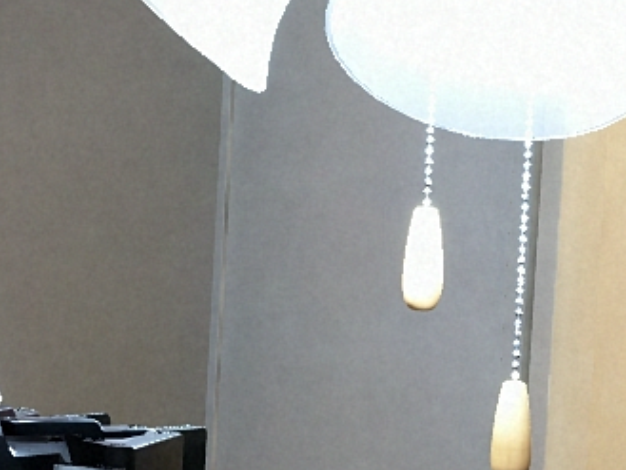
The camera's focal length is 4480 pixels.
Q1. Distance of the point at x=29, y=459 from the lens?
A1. approximately 161 centimetres

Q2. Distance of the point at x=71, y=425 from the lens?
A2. approximately 165 centimetres

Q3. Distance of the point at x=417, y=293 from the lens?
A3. approximately 182 centimetres

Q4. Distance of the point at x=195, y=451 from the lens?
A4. approximately 171 centimetres

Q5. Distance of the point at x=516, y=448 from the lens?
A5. approximately 179 centimetres

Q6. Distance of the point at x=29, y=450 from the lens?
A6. approximately 162 centimetres

